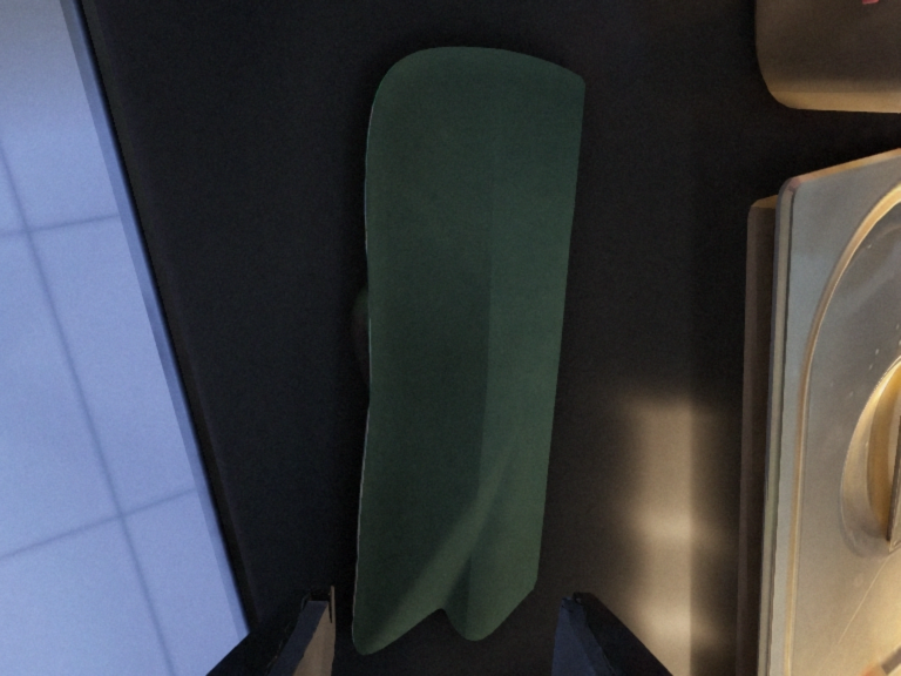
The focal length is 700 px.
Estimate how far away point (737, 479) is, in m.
0.33
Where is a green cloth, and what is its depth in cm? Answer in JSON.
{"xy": [460, 498], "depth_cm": 22.6}
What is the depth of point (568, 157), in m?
0.22
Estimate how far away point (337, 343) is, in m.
0.20
